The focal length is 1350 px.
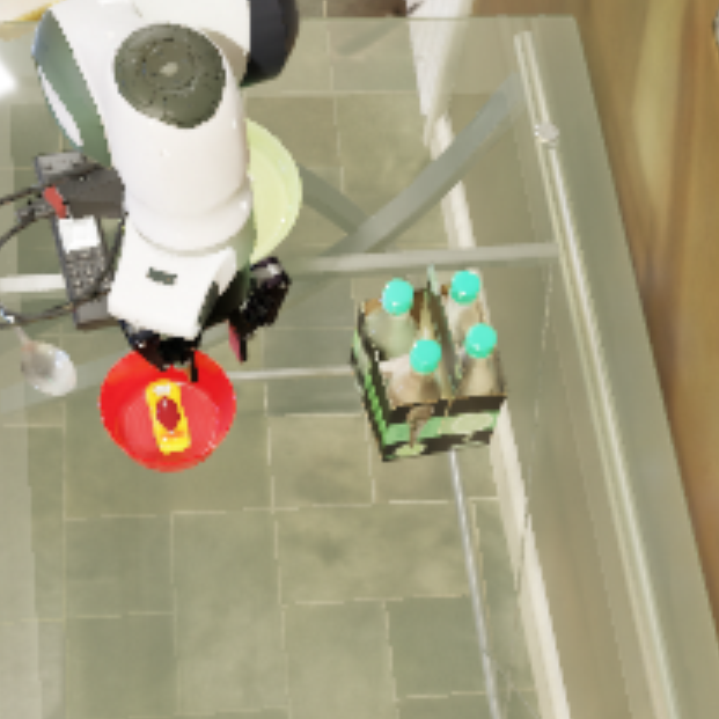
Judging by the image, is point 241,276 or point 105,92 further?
point 241,276

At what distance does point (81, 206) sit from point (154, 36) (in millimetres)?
197

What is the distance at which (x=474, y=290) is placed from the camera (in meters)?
1.174

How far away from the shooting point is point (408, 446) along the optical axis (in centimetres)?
125.3

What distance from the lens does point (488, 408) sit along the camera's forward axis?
121.9 centimetres

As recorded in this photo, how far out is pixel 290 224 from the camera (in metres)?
1.368

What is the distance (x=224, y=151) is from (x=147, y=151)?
48mm

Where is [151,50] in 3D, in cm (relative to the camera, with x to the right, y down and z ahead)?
(-12.6, -18.7, 87.2)

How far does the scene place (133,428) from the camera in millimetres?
1261

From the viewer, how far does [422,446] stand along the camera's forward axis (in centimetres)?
126.0

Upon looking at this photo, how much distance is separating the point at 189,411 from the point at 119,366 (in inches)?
3.07

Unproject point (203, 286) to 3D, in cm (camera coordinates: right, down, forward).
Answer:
(-10.8, -4.9, 96.4)

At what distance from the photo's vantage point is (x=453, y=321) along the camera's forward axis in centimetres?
121.1

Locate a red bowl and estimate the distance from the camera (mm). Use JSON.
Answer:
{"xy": [220, 408], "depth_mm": 1269}

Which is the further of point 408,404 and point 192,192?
point 408,404

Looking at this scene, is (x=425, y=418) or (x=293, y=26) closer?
(x=293, y=26)

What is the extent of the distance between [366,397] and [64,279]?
0.304 meters

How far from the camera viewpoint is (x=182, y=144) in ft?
2.856
